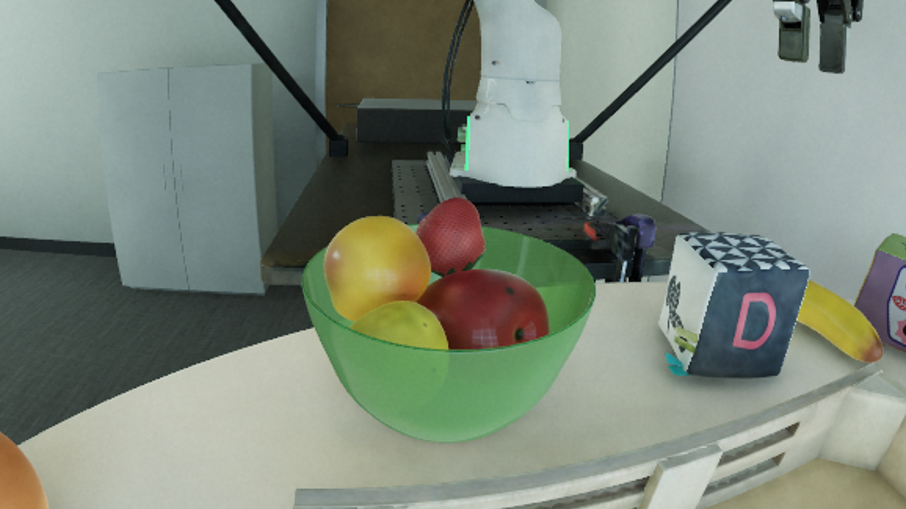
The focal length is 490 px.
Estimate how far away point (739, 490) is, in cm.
17.5
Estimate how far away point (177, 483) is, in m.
0.18
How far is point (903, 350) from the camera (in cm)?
26.6
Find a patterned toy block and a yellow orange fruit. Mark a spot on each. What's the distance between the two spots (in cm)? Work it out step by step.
Patterned toy block: pixel (717, 281), depth ≈ 26.1 cm
Yellow orange fruit: pixel (367, 249), depth ≈ 24.6 cm
Difference across the image ≈ 20.7 cm
Depth difference = 26.1 - 24.6 = 1.5 cm
Straight-line distance = sqrt(difference across the image^2 + depth difference^2) = sqrt(20.7^2 + 1.5^2) = 20.8 cm
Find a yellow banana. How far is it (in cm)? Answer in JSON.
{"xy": [840, 315], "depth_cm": 29.1}
